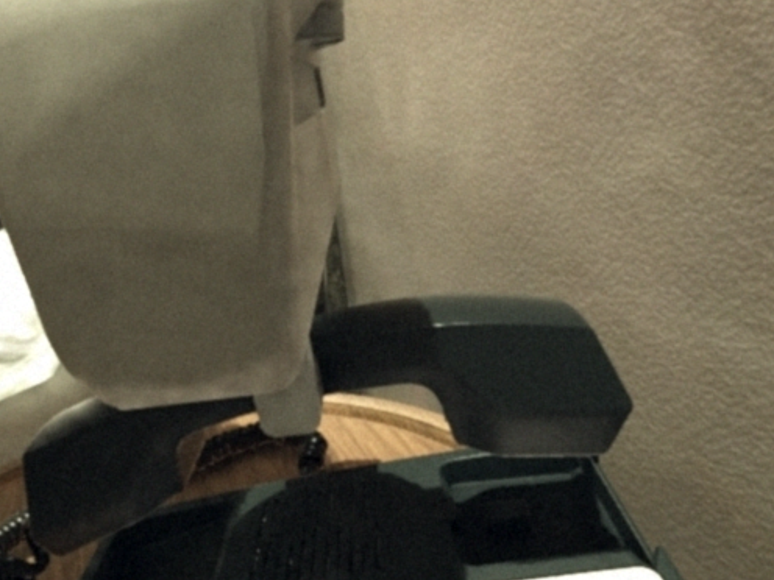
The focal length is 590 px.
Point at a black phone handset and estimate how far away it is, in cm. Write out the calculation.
Location: (492, 350)
Edge pixels: (471, 293), (471, 448)
Apparent span = 448 - 293 = 155 px
True span: about 5.0 cm
Distance from the camera = focal length * true span / apparent span = 590 * 5.0 / 155 = 19.0 cm
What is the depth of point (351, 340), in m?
0.18
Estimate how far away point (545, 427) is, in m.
0.17
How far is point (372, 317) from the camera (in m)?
0.19
